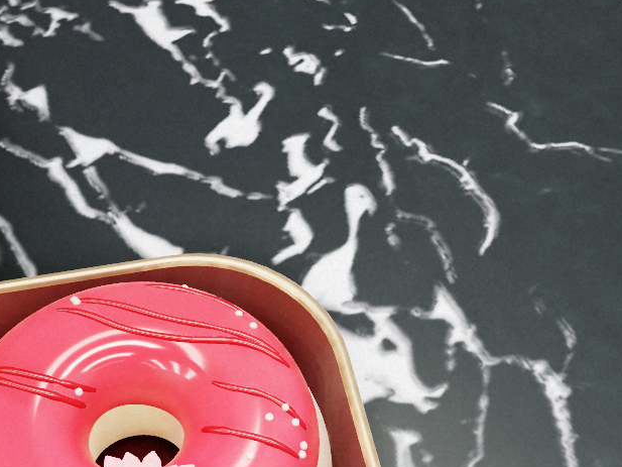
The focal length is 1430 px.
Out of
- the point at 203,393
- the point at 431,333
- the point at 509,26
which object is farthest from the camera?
the point at 509,26

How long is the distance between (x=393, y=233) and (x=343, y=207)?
0.043 feet

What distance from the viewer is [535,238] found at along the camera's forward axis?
31.4cm

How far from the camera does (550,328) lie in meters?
0.299

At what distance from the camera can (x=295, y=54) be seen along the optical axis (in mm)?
346

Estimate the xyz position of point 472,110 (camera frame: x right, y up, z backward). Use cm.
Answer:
(3.8, 2.9, -33.7)

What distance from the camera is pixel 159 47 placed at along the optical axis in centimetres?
34.6

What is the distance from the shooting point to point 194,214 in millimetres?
315

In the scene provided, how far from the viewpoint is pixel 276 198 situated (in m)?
0.318

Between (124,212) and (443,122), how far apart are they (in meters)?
0.077

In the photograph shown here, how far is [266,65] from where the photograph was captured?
34.3cm

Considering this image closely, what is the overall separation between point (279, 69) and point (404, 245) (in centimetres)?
5.9

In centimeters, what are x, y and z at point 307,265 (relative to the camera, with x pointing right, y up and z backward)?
(-0.1, -0.7, -30.7)

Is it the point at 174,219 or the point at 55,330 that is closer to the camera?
the point at 55,330

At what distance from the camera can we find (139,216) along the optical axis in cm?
31.4

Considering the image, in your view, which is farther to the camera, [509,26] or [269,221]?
[509,26]

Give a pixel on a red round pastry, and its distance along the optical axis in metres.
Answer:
(23,427), 0.244 metres

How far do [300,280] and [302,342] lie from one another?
0.031m
